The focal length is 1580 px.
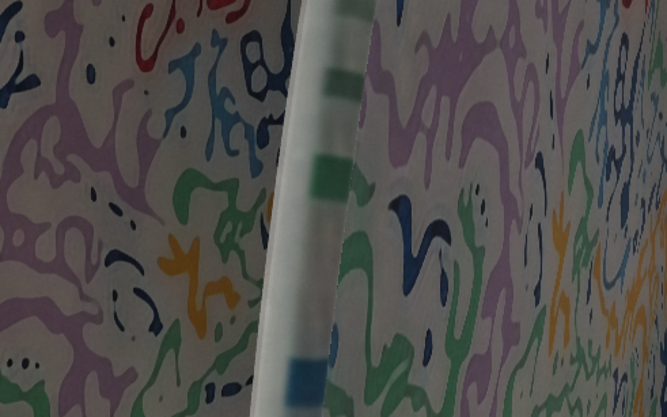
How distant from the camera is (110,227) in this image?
194 millimetres

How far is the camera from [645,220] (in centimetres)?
23.2

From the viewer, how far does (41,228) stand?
18.0 cm

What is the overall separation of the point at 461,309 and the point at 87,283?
0.07m

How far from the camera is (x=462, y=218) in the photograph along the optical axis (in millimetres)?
126

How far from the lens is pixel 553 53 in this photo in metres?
0.15

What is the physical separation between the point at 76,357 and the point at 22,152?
0.091ft

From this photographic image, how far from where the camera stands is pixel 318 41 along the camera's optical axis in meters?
0.07

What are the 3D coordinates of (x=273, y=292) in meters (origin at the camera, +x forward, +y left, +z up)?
(0.068, 0.003, -0.004)

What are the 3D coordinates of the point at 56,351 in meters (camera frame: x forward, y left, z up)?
(0.185, 0.032, -0.017)

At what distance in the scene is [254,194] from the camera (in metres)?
0.23

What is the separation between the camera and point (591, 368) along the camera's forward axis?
0.656 feet

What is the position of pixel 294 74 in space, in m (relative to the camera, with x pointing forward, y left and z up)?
(0.073, 0.002, 0.006)

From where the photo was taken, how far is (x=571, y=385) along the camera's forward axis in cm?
18.6

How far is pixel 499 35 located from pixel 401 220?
2.6cm

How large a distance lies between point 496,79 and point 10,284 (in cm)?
7.0
